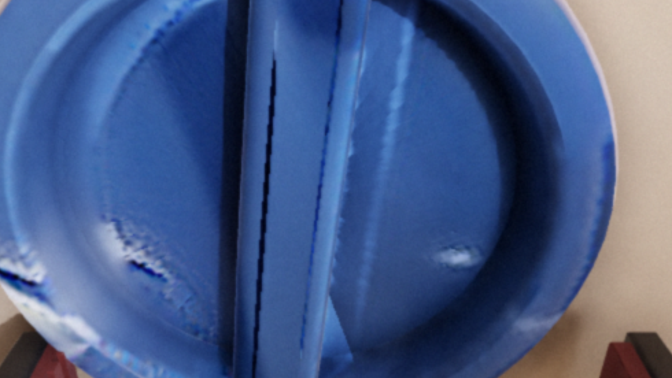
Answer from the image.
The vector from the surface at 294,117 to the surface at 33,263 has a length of 4 cm.
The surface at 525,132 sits 9 cm from the camera.
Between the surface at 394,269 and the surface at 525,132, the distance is 3 cm.
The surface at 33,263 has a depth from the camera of 9 cm.
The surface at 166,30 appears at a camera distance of 9 cm.
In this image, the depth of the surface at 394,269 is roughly 10 cm.
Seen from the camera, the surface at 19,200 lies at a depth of 9 cm.
